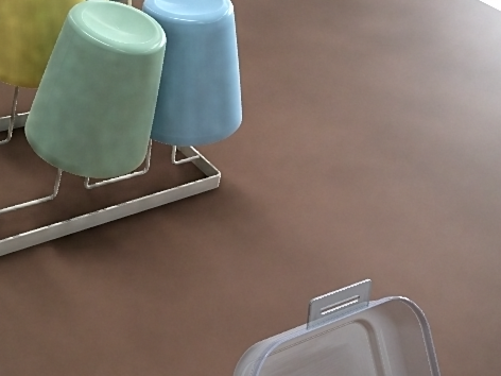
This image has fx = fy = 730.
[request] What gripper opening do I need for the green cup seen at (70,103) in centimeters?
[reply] 6.6 centimeters
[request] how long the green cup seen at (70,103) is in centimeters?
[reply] 10.4 centimeters
